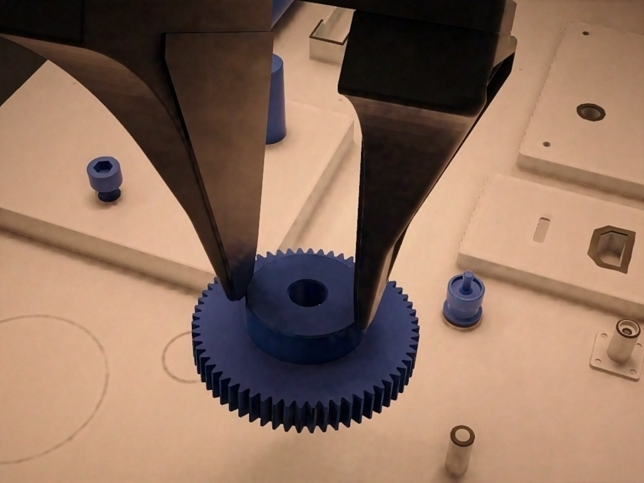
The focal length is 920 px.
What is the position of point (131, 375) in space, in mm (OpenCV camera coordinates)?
(-68, 48, 326)

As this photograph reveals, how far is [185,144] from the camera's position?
0.618 ft

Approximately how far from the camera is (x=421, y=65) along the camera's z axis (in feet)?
0.42

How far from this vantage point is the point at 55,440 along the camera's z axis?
0.31 metres

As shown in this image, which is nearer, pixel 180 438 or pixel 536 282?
pixel 180 438

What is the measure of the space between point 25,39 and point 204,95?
0.05 metres

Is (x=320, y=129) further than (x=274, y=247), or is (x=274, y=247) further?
(x=320, y=129)

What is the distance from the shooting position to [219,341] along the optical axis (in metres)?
0.24

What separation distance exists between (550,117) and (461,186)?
0.184ft

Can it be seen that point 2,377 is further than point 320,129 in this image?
No

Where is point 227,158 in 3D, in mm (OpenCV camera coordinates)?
(-22, -19, 213)

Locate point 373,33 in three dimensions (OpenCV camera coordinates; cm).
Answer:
(0.7, -2.9, 12.9)

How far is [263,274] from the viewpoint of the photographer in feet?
0.82

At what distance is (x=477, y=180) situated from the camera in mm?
395

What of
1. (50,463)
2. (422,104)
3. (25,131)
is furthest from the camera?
(25,131)

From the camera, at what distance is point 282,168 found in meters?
0.38

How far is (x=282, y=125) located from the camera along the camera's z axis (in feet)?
1.27

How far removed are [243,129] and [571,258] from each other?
0.18 metres

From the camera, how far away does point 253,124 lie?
8.99 inches

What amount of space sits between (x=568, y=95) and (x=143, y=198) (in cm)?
19.9

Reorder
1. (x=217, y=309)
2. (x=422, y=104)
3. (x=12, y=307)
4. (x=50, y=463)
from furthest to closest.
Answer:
1. (x=12, y=307)
2. (x=50, y=463)
3. (x=217, y=309)
4. (x=422, y=104)

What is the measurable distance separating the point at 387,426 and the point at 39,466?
116 millimetres

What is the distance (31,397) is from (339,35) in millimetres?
245
